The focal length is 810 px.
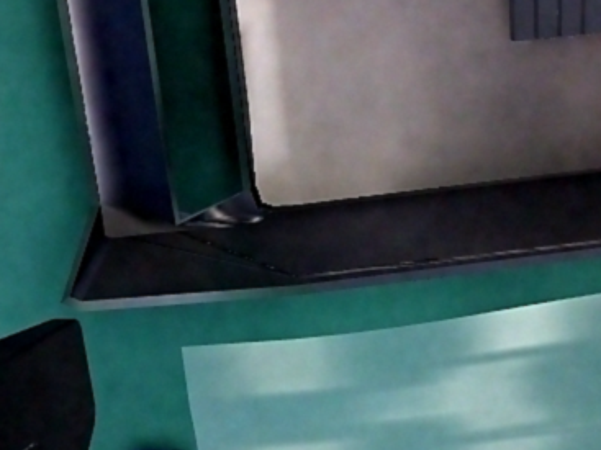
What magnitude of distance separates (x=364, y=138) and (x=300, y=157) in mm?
14

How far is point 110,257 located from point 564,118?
0.10 meters

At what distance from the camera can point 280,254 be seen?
0.484 feet

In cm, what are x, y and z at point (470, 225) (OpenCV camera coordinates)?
(3.3, 0.0, 15.4)

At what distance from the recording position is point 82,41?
0.16m

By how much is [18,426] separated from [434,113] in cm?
12.0

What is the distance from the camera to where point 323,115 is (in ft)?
0.57

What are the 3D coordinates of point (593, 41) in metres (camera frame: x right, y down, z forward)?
(0.064, -0.040, 0.172)

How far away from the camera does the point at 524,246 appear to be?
0.456ft

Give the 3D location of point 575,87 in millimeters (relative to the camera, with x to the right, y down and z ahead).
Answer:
(60, -30, 175)

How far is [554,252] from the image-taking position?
136 mm

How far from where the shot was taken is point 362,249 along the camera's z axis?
14.7 cm

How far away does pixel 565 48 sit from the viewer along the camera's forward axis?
0.566ft

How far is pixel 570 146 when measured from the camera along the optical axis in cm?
17.8

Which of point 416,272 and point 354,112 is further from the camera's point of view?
point 354,112

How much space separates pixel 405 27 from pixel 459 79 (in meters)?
0.02

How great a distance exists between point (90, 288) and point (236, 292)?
0.084 ft

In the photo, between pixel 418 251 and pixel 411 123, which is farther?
pixel 411 123

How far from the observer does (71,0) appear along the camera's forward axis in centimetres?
15.3

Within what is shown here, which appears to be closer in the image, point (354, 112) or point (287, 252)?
point (287, 252)
